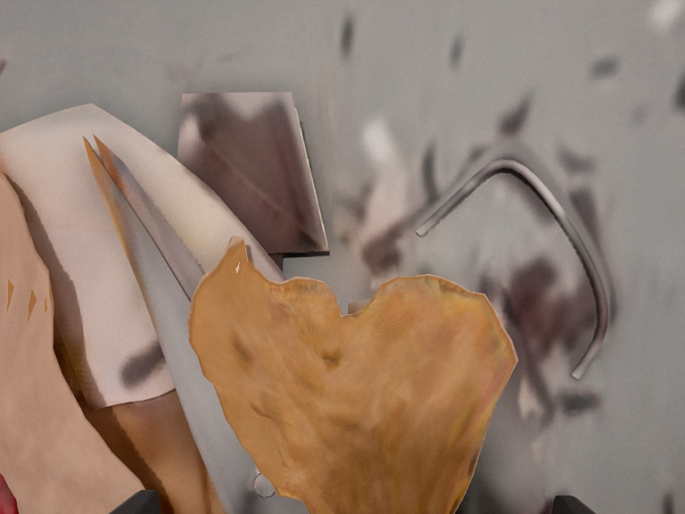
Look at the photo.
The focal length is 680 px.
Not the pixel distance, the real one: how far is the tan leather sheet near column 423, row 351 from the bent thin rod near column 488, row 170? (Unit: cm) Roughly 7.2 cm.
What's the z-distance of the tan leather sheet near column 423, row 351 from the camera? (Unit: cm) 18.9 cm from the camera.
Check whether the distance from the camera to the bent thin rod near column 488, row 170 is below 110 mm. No.
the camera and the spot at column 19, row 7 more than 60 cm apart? No.
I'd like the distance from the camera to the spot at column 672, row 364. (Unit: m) 0.213 m or so.
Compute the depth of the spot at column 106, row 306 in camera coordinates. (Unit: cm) Maybe 21.4 cm.
